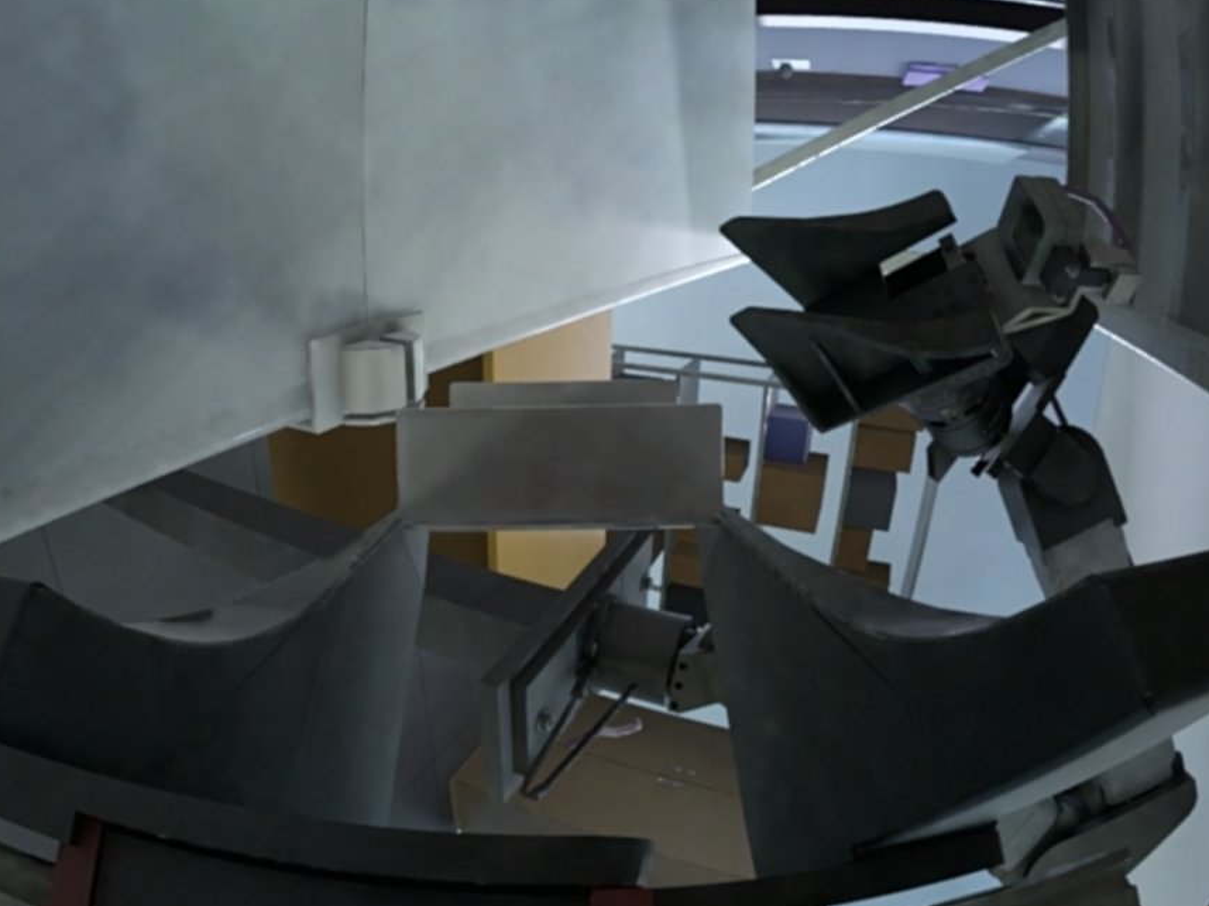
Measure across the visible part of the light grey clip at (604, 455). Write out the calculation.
Physical size ≈ 6.0 cm
Opposite edges: (398, 455), (723, 455)
Apparent size = 723 − 398 = 325 px
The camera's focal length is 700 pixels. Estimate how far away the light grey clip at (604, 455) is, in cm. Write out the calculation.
Depth = focal length × physical size / apparent size = 700 × 6.0 / 325 = 12.9 cm
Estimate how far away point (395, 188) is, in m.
0.234
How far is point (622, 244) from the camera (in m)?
0.441
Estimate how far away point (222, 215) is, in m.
0.168
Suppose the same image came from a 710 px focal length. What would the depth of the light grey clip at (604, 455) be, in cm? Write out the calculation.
Depth = focal length × physical size / apparent size = 710 × 6.0 / 325 = 13.1 cm
